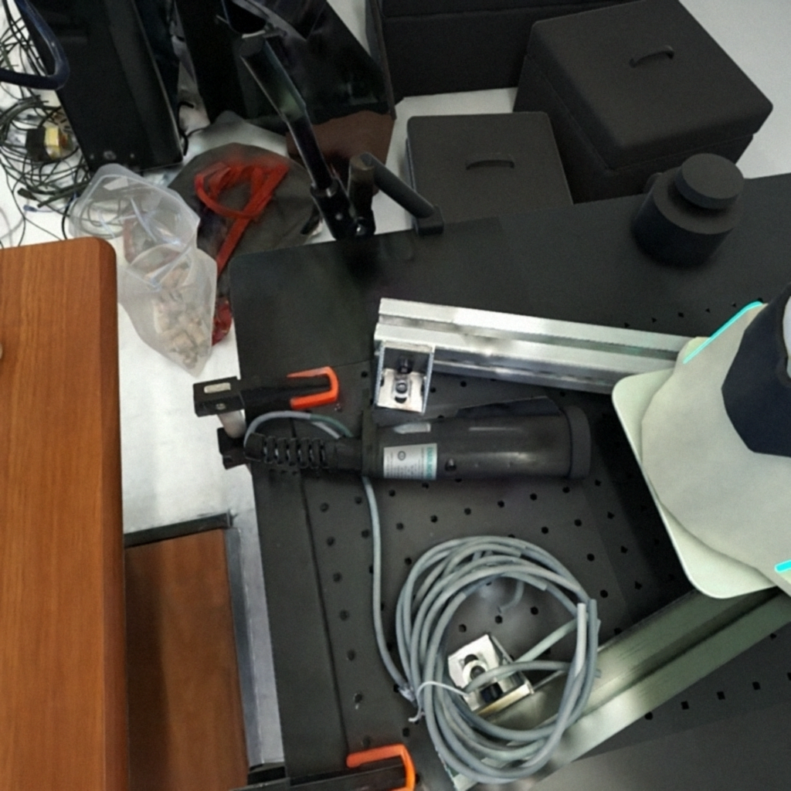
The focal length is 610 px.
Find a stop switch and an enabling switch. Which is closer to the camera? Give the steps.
Stop switch: pixel (670, 223), depth ≈ 52.7 cm
Enabling switch: pixel (513, 425), depth ≈ 43.2 cm
Comparison: 43.2 < 52.7
Closer to the camera: enabling switch
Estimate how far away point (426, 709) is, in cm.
33.4
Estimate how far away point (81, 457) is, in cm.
41.6
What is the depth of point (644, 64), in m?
1.38
